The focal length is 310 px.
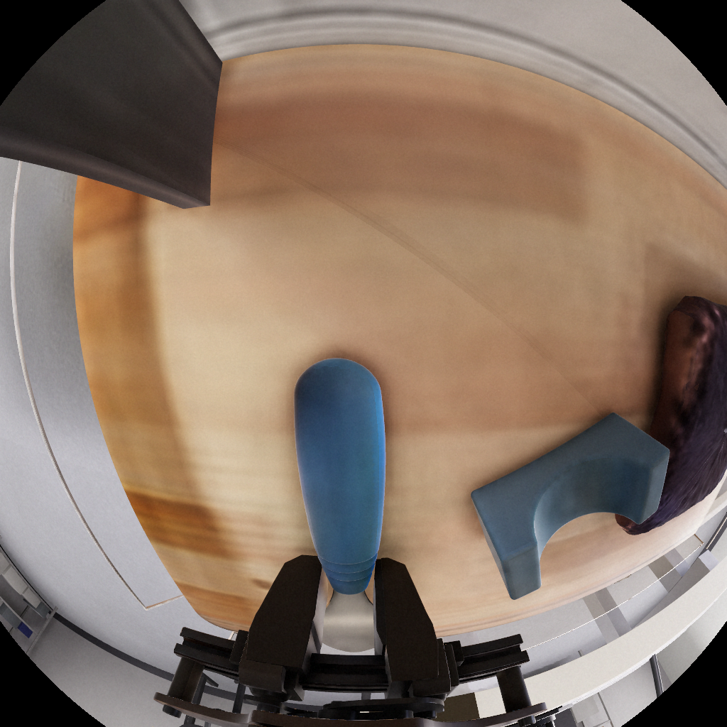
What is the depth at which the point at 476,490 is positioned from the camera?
0.087 metres

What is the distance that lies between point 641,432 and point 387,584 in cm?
9.2

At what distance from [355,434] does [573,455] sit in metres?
0.070

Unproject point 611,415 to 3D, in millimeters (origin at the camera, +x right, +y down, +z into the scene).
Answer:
(86, 18, 81)

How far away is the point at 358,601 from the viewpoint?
0.289ft

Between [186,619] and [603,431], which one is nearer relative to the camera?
[603,431]

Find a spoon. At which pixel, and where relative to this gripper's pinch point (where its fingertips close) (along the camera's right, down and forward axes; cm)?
(336, 437), offset (-0.1, -5.9, -2.9)

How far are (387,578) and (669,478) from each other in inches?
4.49

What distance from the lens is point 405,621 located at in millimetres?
61

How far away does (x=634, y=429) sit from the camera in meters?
0.069

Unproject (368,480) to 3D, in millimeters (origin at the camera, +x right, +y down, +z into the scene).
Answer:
(1, 28, 69)

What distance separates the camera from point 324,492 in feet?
0.225

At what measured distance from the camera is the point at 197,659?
0.047m

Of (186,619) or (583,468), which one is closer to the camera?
(583,468)

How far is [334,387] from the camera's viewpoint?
0.205ft

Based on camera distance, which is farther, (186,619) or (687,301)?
(186,619)

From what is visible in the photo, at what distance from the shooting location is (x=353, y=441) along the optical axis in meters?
0.065
